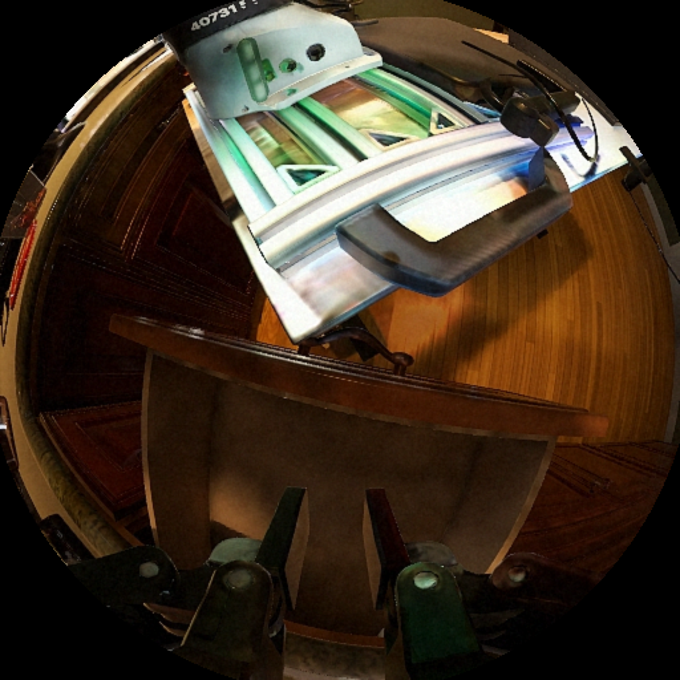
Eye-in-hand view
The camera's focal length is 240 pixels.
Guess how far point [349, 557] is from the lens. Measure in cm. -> about 21.7 cm
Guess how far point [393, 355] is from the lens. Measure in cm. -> about 17.7 cm
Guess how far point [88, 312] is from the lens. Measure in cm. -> about 27.4 cm
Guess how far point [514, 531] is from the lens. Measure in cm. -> about 10.8 cm
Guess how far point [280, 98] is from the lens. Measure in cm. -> about 15.1 cm
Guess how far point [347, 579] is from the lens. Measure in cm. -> about 21.3 cm
